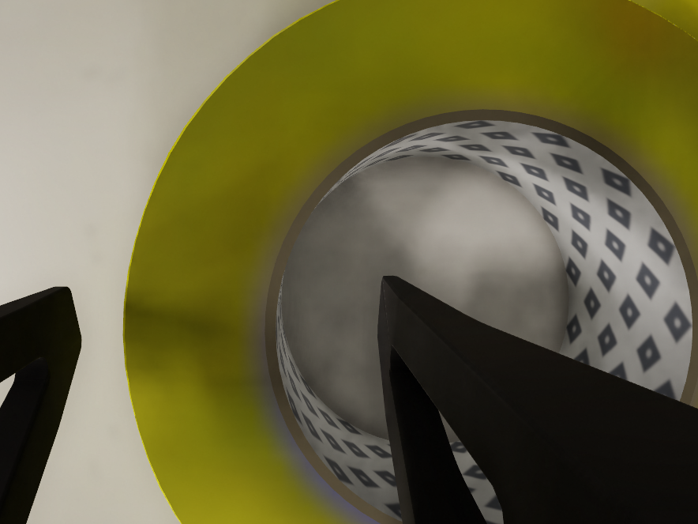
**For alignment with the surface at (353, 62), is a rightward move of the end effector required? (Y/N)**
Y

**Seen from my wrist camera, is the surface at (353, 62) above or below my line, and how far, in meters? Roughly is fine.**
0.04 m up

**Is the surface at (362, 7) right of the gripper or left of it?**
right

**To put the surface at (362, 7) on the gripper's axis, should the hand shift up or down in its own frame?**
up

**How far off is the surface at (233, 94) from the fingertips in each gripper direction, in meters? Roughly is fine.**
0.00 m to the right, then 0.04 m up, then 0.01 m forward

